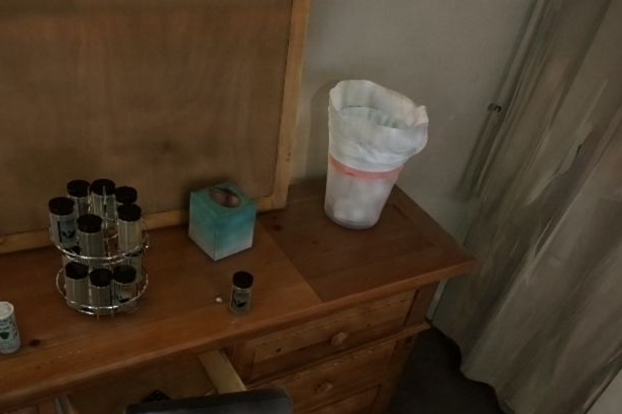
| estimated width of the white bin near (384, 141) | 0.21 metres |
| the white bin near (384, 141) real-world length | 0.37 metres |
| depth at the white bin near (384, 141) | 1.45 metres |
